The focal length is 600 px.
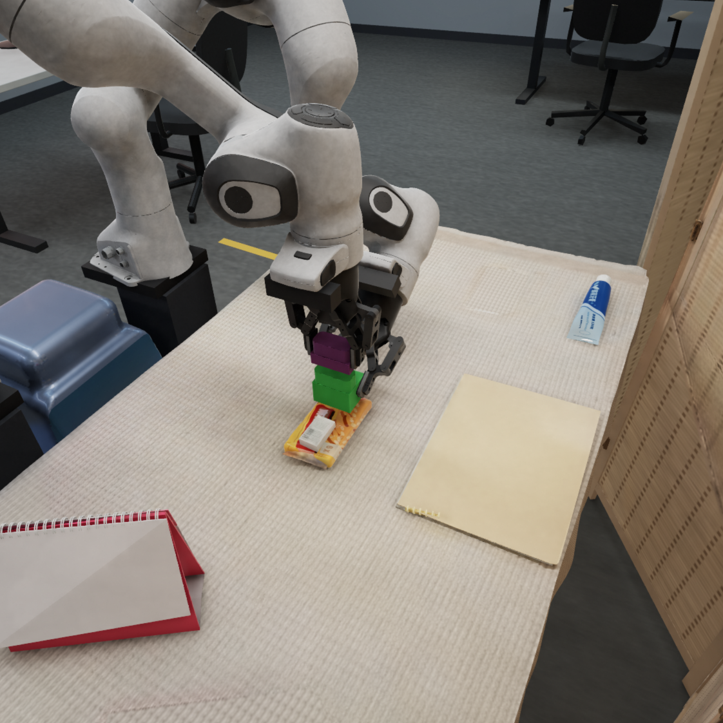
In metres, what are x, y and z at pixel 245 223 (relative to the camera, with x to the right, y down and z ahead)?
(-0.132, -0.156, 0.671)

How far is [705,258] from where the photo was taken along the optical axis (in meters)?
1.138

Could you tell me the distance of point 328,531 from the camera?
30.83 inches

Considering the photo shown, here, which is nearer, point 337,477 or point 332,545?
point 332,545

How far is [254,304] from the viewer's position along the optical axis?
117.5 cm

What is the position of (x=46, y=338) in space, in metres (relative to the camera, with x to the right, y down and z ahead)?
(-0.566, -0.041, 1.057)

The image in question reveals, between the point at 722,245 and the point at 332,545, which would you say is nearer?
the point at 332,545

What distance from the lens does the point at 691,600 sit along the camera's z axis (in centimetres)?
127.2

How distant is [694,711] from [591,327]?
0.665m

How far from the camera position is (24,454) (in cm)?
99.7

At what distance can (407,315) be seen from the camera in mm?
1142

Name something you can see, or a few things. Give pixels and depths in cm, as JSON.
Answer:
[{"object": "purple block", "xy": [334, 354], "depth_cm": 83.1}, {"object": "small white box", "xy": [321, 423], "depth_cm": 88.2}]

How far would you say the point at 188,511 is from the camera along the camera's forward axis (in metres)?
0.810

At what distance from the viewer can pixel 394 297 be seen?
0.874 meters

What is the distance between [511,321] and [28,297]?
93.9 centimetres

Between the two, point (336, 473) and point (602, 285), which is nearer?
point (336, 473)

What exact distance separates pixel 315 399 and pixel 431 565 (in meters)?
0.295

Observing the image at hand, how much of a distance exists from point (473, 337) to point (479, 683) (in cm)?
59.5
